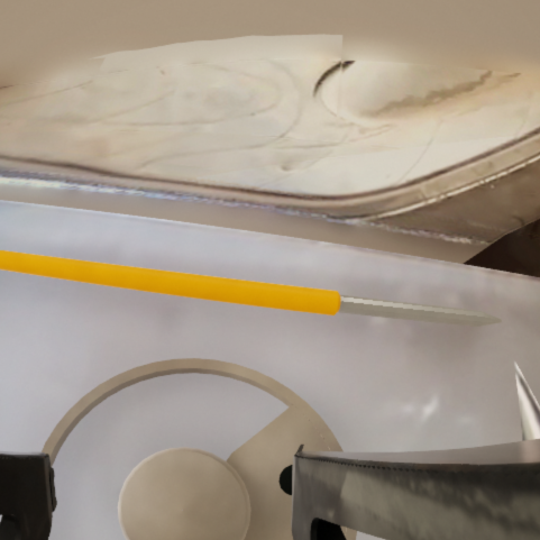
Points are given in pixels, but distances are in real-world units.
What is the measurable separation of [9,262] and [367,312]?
11.1 cm

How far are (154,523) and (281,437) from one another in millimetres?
41

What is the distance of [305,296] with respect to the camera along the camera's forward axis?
12.6cm

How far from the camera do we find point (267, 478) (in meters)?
0.108

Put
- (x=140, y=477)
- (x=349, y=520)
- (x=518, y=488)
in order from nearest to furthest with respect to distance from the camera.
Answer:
(x=518, y=488) < (x=349, y=520) < (x=140, y=477)

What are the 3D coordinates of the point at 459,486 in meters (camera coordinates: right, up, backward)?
(0.014, -0.016, -0.028)

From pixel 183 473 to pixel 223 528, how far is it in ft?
0.056

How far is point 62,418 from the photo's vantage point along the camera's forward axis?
4.24 inches

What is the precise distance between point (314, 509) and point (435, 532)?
1.44 inches

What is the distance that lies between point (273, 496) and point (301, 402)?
27mm

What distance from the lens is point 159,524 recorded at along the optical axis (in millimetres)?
92

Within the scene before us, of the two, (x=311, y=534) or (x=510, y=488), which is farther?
(x=311, y=534)

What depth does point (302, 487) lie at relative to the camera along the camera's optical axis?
7.1 cm

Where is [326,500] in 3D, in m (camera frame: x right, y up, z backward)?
(0.009, -0.033, -0.057)

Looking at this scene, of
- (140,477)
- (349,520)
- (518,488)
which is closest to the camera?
(518,488)

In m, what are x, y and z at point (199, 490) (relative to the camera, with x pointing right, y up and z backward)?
(-0.016, -0.054, -0.098)

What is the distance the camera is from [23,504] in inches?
2.30

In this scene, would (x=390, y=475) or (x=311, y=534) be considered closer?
(x=390, y=475)

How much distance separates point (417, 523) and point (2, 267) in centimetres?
13.4

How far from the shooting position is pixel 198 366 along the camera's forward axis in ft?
0.398

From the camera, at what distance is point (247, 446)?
0.366 feet

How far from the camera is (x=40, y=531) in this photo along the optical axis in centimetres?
6.4
